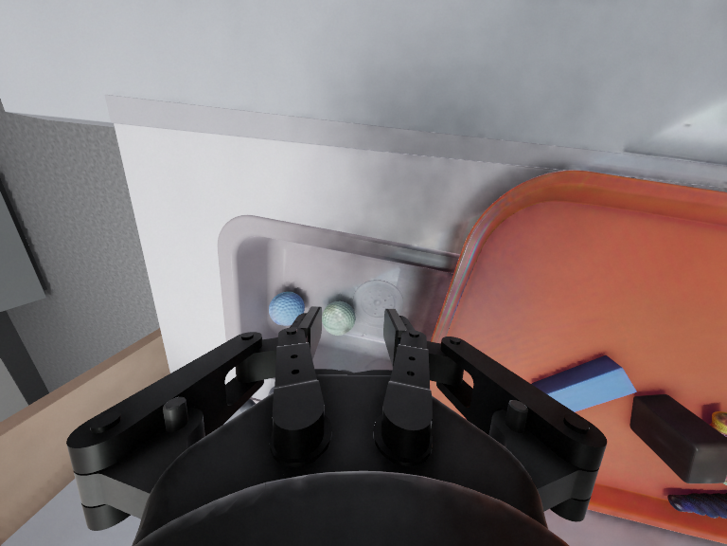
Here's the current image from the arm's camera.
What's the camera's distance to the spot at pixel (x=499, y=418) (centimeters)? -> 7.1 centimetres
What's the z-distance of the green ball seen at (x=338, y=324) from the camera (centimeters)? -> 24.1 centimetres
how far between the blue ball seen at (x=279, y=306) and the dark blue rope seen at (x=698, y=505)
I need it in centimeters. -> 45.8 centimetres
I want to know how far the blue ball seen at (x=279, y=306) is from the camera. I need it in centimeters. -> 24.6 centimetres
